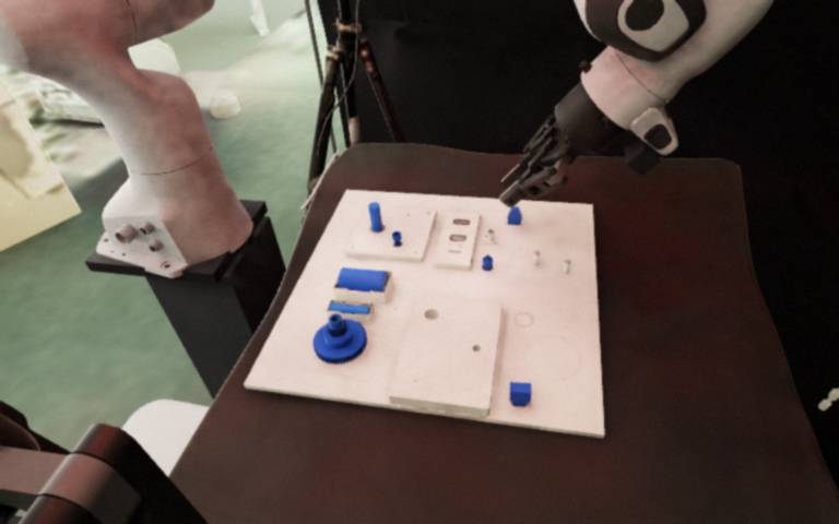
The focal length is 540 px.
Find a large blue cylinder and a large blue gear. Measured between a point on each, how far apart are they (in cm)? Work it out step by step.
Large blue cylinder: at (366, 280), depth ≈ 67.4 cm
Large blue gear: at (321, 341), depth ≈ 63.0 cm
Difference in the image plane ≈ 8.4 cm
Depth difference = 67.4 - 63.0 = 4.4 cm
Straight-line distance = √(difference in the image plane² + depth difference²) = √(8.4² + 4.4²) = 9.5 cm
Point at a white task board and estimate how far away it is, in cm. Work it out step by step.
Location: (438, 316)
Edge pixels: (298, 279), (598, 321)
Apparent size = √((598 - 298)² + (321 - 279)²) = 303 px
Physical size ≈ 38.4 cm
Depth = focal length × physical size / apparent size = 540 × 38.4 / 303 = 68.4 cm
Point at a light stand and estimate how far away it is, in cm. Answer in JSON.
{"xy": [352, 46], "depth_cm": 94.7}
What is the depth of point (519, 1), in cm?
133.8
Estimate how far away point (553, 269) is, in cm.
70.8
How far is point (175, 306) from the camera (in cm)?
82.5
